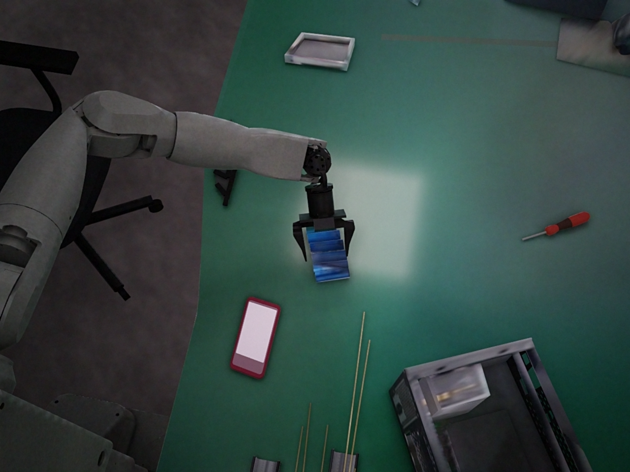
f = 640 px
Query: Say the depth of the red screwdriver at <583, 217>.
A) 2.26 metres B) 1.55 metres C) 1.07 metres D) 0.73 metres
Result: B
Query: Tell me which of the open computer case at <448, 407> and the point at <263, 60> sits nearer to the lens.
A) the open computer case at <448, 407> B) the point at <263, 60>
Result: A
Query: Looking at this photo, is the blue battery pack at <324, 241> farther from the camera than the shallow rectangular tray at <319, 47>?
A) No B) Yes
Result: A
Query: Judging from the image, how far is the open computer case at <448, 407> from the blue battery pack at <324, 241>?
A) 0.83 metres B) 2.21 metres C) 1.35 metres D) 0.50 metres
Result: D
